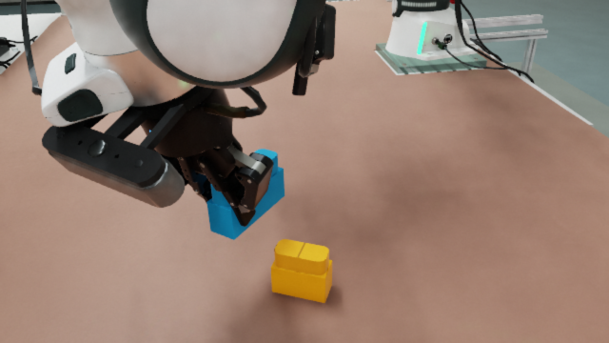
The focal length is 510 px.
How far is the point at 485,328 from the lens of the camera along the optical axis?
1.757ft

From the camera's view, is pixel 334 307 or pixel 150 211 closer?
pixel 334 307

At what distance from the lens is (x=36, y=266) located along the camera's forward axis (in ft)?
2.057

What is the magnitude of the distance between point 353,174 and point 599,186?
0.369 metres

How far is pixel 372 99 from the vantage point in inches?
42.10

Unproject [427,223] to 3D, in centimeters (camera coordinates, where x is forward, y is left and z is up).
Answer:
(69.5, -16.8, -7.1)

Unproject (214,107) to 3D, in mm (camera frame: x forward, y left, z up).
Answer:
(375, 66, 47)

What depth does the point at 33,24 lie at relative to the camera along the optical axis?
5.494ft

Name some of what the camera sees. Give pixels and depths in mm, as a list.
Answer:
- yellow block [305,275]: 555 mm

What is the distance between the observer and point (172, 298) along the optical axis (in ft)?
1.893

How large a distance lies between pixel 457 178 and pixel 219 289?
412mm

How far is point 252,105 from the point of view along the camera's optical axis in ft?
3.444

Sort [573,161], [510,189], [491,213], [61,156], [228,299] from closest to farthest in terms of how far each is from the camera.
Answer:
[61,156]
[228,299]
[491,213]
[510,189]
[573,161]

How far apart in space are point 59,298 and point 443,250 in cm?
46.1

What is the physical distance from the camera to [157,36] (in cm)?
23.0

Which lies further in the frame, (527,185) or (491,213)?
(527,185)

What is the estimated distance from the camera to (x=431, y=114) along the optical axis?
100.0 centimetres

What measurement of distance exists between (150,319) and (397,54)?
910mm
